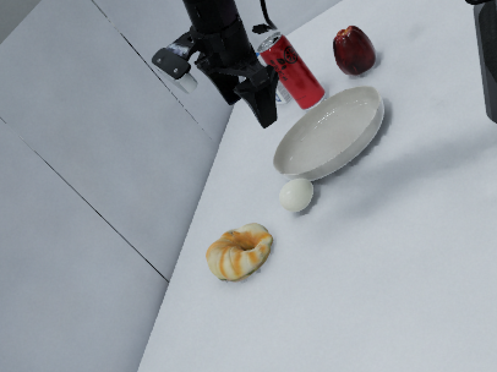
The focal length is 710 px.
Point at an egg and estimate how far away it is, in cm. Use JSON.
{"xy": [295, 200], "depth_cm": 107.0}
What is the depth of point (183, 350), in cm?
103.8
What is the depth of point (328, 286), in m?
0.919
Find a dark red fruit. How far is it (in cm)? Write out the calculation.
Position in the image: (361, 50)
Endpoints: (342, 29), (363, 71)
Apparent size = √((363 − 342)² + (71 − 29)²) = 47 px
True size ≈ 8.6 cm
Depth = focal length × true size ÷ apparent size = 710 × 8.6 ÷ 47 = 129.9 cm
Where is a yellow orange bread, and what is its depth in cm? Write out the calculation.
Position in the image: (233, 262)
Endpoints: (214, 275), (266, 228)
Apparent size = √((266 − 214)² + (275 − 228)²) = 70 px
True size ≈ 10.7 cm
Depth = focal length × true size ÷ apparent size = 710 × 10.7 ÷ 70 = 108.5 cm
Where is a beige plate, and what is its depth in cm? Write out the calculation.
Position in the image: (309, 151)
Endpoints: (279, 173), (381, 96)
Apparent size = √((381 − 279)² + (173 − 96)²) = 128 px
True size ≈ 20.8 cm
Depth = focal length × true size ÷ apparent size = 710 × 20.8 ÷ 128 = 115.4 cm
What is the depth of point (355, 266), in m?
0.913
